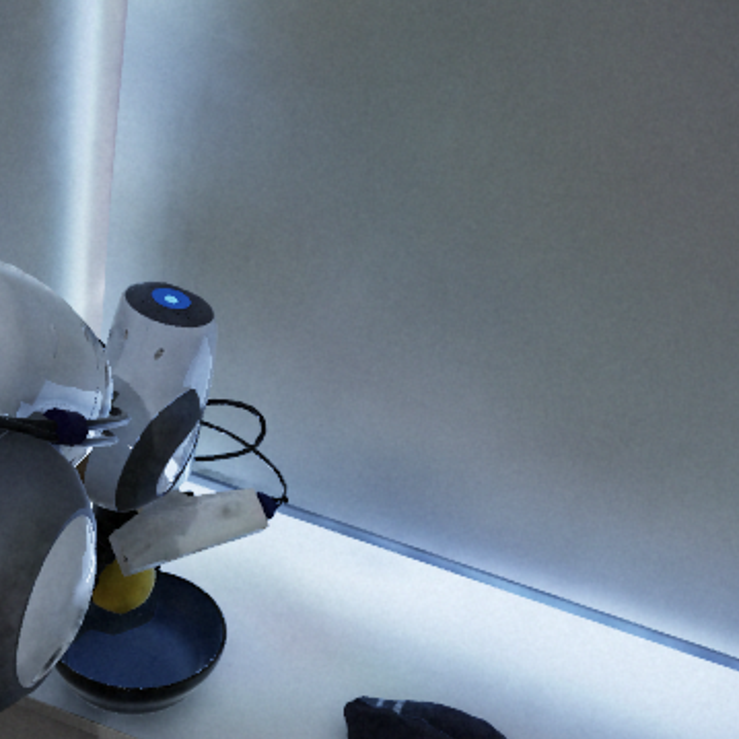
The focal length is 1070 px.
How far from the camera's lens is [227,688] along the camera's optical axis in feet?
3.662

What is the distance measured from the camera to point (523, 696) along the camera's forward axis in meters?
1.191

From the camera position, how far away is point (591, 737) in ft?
3.789

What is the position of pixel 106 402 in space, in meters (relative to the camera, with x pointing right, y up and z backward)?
(-0.140, -0.018, -0.565)

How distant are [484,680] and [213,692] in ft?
1.021

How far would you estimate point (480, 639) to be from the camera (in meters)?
1.263

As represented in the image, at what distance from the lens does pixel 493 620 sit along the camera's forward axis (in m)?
1.297

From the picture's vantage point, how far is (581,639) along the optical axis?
1.298 metres

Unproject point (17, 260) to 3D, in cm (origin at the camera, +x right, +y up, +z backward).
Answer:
(-36.1, 11.1, -110.1)

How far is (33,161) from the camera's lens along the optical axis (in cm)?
108.0

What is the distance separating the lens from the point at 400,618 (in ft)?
4.160

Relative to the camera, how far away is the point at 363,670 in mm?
1180

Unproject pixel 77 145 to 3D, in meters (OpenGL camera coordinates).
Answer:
(-0.312, 0.237, -1.155)

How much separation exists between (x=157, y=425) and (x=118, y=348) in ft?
0.271
